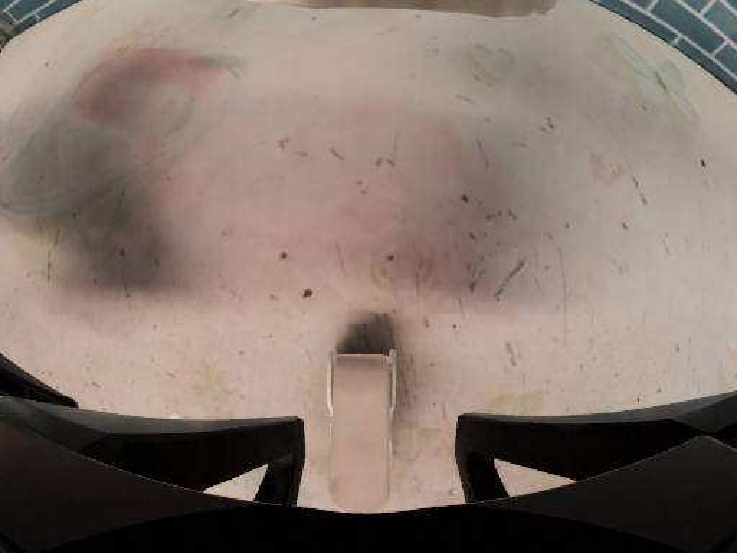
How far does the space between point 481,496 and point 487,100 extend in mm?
196

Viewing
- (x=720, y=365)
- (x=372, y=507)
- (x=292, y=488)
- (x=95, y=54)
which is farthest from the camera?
(x=95, y=54)

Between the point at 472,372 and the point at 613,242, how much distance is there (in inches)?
4.52

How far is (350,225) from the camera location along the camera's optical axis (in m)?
0.160

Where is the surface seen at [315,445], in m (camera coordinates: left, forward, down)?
(0.025, 0.144, 0.080)

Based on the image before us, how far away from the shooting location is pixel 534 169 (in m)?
0.166

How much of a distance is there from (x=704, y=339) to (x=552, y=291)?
147 millimetres

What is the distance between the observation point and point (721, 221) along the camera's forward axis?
0.164 metres

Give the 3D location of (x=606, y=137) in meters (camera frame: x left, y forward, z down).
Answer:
(-0.158, 0.172, -0.092)

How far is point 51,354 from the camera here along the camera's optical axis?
14.8 centimetres

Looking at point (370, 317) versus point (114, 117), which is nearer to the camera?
point (370, 317)

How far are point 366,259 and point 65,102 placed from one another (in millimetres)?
300

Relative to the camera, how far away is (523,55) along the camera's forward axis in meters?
0.181

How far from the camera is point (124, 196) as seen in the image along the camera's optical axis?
0.164 metres

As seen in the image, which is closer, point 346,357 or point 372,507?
point 372,507

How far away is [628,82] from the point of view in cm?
18.2

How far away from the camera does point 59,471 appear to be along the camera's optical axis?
0.43 inches

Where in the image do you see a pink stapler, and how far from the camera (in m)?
(351, 422), 0.107 m
